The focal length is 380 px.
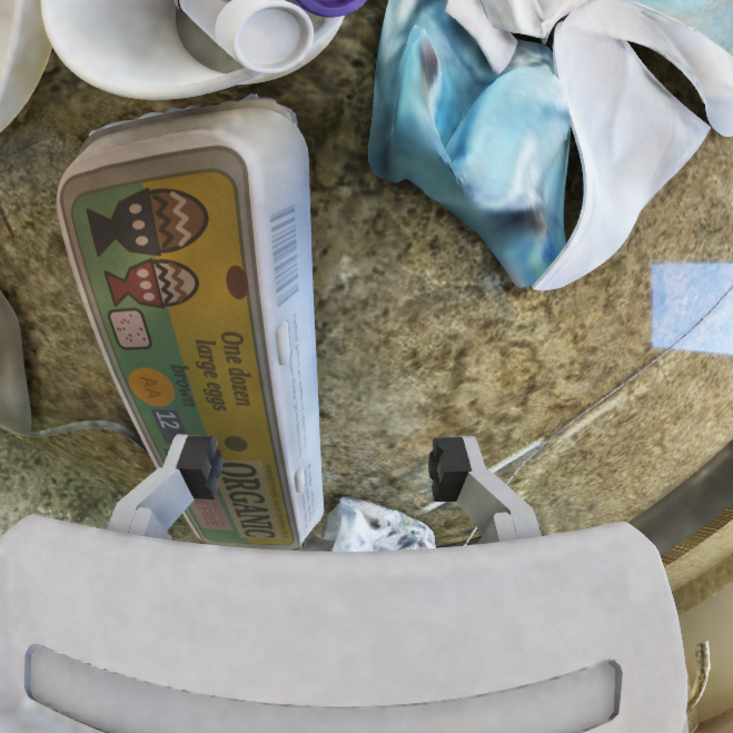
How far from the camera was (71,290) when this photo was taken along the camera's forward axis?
0.623 ft

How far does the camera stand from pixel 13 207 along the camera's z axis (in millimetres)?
149

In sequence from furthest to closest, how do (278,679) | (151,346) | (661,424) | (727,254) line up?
(661,424)
(727,254)
(151,346)
(278,679)

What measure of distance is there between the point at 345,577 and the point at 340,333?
0.162 meters

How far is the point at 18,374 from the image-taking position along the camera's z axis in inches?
8.23

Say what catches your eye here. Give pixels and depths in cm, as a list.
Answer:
- egg carton (200, 319): 13.7 cm
- marker (276, 37): 5.4 cm

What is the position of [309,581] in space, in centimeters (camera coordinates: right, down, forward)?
(-1.2, 4.9, 7.6)

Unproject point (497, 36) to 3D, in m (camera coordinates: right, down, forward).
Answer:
(0.058, -0.139, 0.113)

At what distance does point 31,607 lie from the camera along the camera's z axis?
5.6cm

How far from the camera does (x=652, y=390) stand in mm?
271

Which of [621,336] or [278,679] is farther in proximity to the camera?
[621,336]

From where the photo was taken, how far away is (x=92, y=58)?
0.063 m

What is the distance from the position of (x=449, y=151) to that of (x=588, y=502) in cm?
41.4

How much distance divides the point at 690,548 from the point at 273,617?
3.529 feet

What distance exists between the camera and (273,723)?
0.168ft

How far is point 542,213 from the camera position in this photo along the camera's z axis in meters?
0.145

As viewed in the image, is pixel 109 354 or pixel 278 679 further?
pixel 109 354

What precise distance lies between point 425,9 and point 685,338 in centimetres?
29.6
